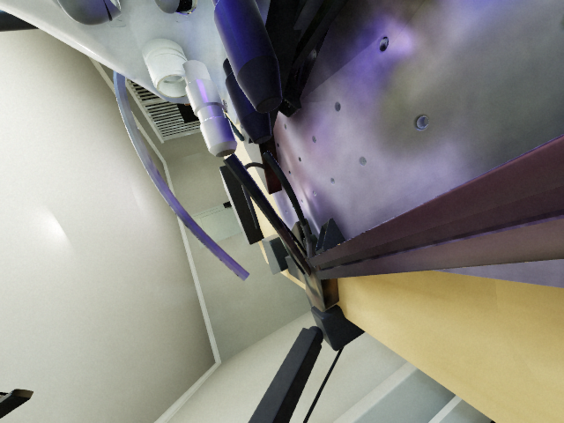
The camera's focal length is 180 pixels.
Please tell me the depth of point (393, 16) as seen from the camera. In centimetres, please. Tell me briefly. About 7.7 cm from the camera.
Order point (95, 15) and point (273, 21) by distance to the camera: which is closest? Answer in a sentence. That would be point (95, 15).
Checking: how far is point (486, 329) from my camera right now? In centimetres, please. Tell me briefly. Estimated at 9.8 cm.
